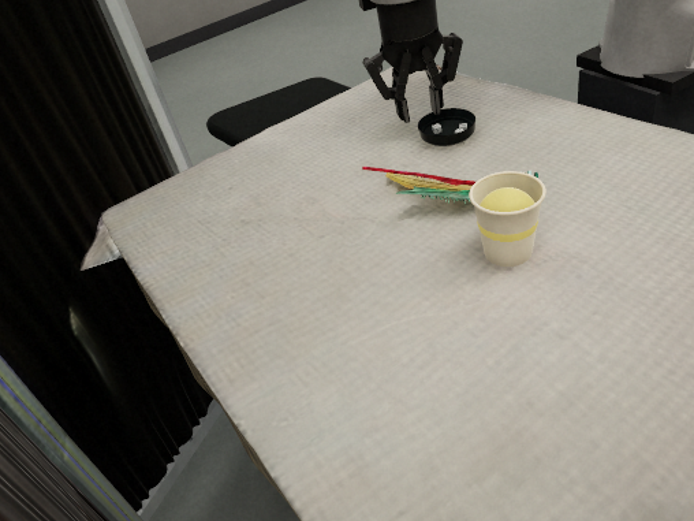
> Which is more close to camera, the feather shuttlecock at column 407, row 181 or the white paper cup at column 507, row 223?
white paper cup
> How much distance separates the camera from pixel column 256, row 101? [cm] Number only.
169.6
> Which is nearest the camera out of pixel column 444, row 129 and pixel column 496, row 192?
pixel column 496, row 192
> In the actual world, the white paper cup at column 507, row 223 is how far from pixel column 529, row 244? [cm] Number only.
4.5
